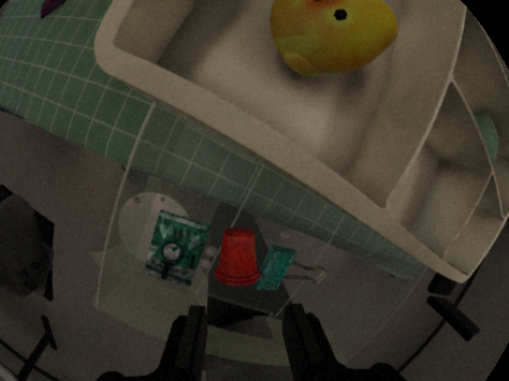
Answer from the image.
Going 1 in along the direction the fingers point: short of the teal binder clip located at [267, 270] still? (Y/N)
Y
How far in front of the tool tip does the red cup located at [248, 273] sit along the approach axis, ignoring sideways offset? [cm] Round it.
~4 cm
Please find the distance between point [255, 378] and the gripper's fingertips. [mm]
~231 mm
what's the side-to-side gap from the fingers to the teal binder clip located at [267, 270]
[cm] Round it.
Right: 2 cm
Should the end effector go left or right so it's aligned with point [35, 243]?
Left
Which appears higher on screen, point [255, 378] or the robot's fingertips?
The robot's fingertips
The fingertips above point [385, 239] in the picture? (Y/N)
N
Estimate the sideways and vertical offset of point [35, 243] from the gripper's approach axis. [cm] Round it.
Left: 34 cm, down: 5 cm
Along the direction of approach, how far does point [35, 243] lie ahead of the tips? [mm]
~143 mm
